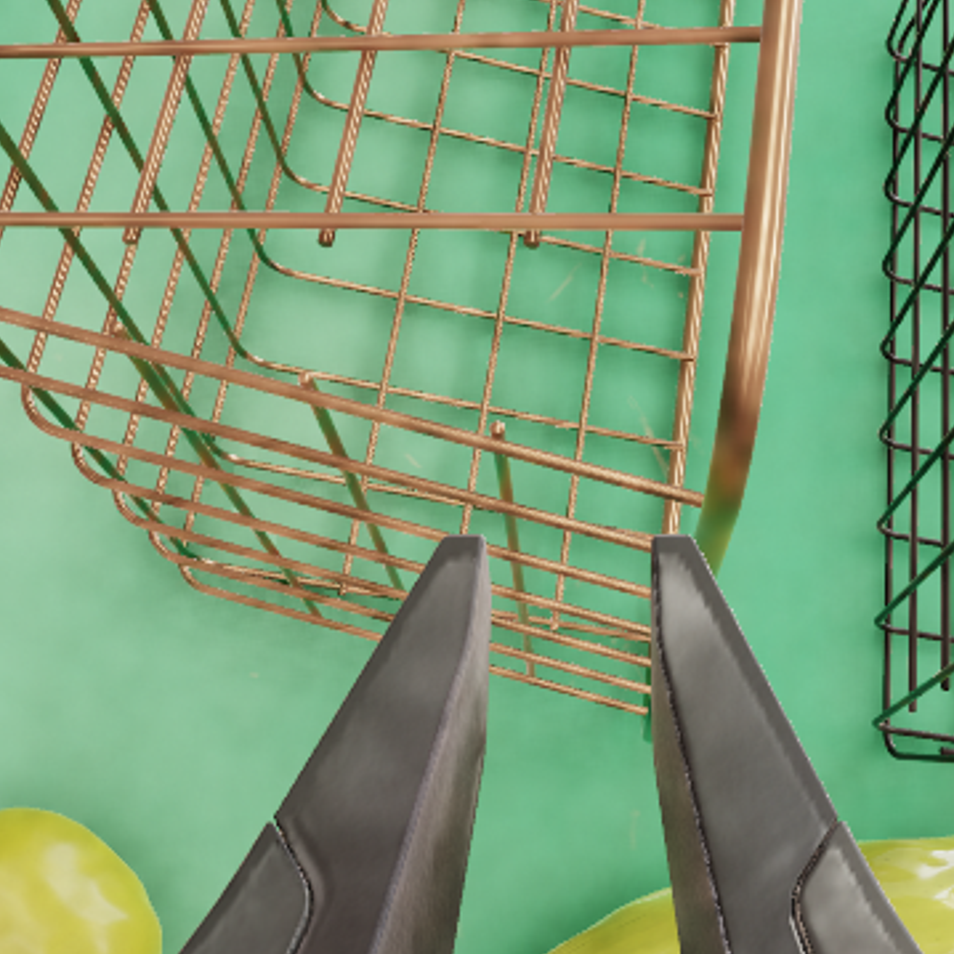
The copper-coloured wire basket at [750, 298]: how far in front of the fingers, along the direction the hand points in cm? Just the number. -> 3.7
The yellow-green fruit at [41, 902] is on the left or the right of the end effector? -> left
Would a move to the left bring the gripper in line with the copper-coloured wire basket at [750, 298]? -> nope
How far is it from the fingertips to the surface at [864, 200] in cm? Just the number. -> 32.7
